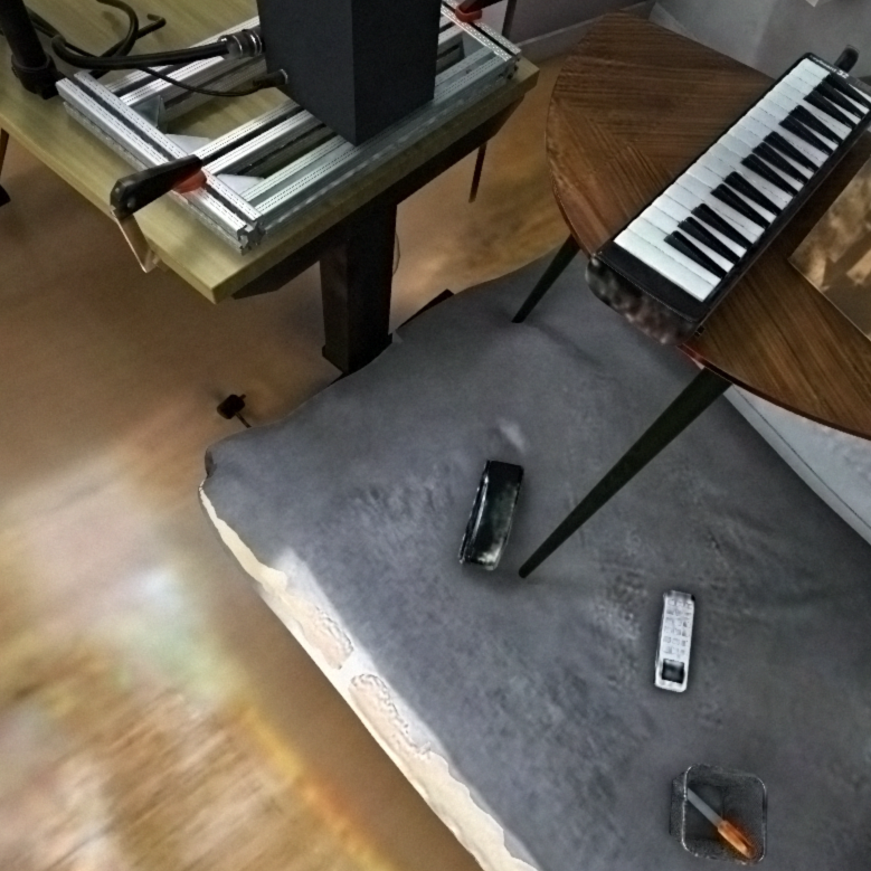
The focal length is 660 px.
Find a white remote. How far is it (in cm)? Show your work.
Position in the image: (677, 633)
Edge pixels: (669, 689), (680, 591)
Size in the image = √((680 − 669)² + (689 − 591)²) = 99 px
True size ≈ 14.4 cm
Depth = focal length × true size / size in the image = 660 × 14.4 / 99 = 96.0 cm
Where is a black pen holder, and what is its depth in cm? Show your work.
Position in the image: (713, 794)
Edge pixels: (669, 805), (766, 821)
Size in the image = √((766 − 669)² + (821 − 805)²) = 98 px
True size ≈ 12.7 cm
Depth = focal length × true size / size in the image = 660 × 12.7 / 98 = 85.5 cm
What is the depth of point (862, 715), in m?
0.950
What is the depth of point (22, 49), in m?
0.715
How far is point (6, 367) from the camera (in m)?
1.400
